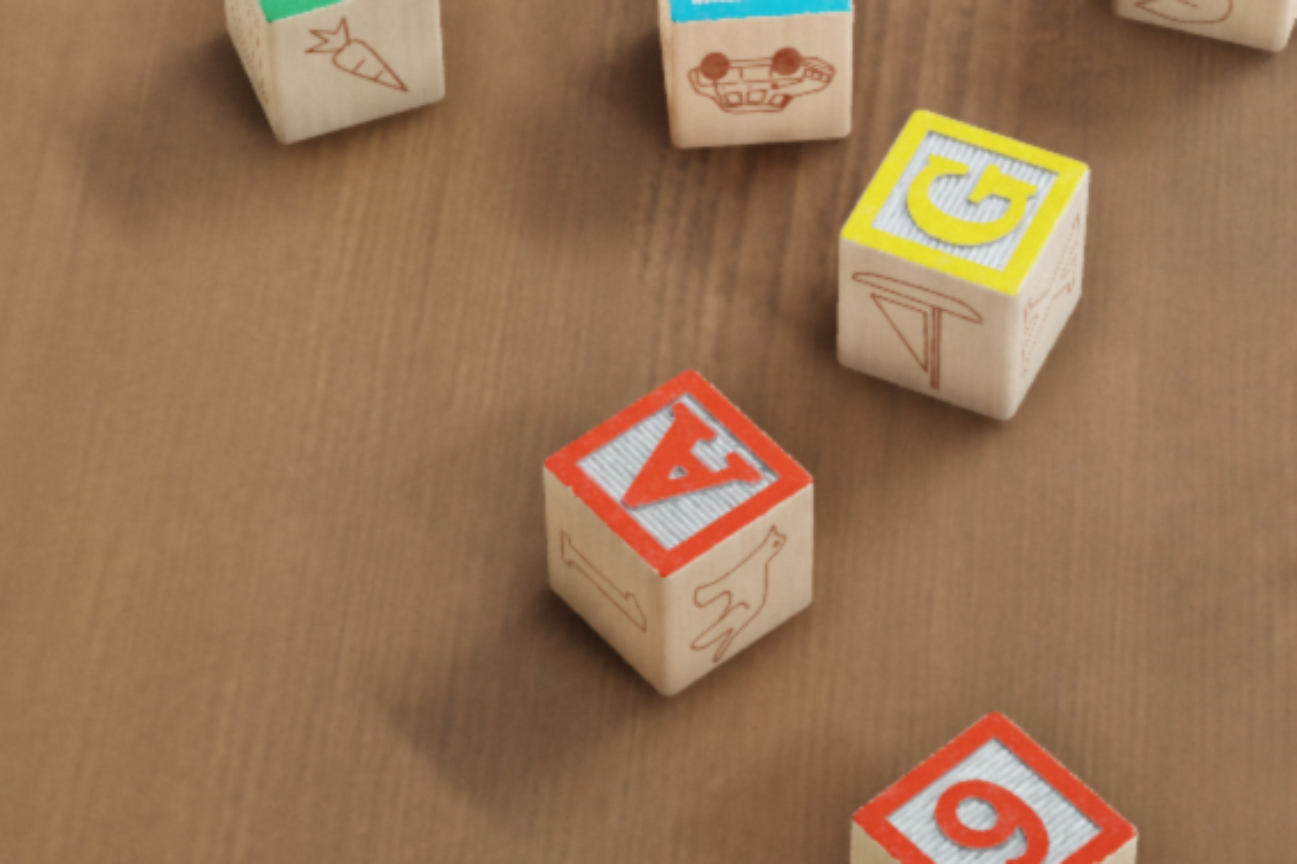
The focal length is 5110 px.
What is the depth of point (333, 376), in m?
0.81
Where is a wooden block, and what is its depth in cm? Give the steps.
Position in the image: (938, 218)
Edges: (917, 391), (1003, 135)
Span in pixels = sqrt((1003 - 917)^2 + (391 - 135)^2) = 270 px
Physical span ≈ 4.2 cm
Distance from the camera = focal length * physical span / span in pixels = 5110 * 4.2 / 270 = 79.5 cm
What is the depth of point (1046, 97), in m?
0.84
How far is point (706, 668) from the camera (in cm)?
76.5
